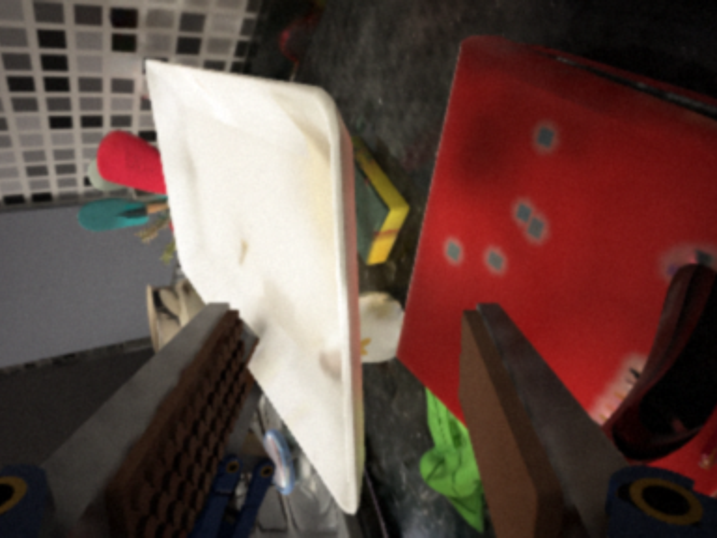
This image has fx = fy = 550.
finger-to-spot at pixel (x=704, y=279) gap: 20 centimetres
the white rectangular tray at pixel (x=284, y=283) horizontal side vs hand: left
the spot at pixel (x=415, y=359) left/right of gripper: right
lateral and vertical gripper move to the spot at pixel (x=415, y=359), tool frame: right by 3 centimetres, down by 12 centimetres
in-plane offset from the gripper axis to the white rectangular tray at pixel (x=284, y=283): left by 3 centimetres, down by 2 centimetres
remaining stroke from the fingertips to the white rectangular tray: 10 centimetres
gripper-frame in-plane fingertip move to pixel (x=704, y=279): right by 15 centimetres, down by 3 centimetres
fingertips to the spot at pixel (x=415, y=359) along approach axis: 22 centimetres
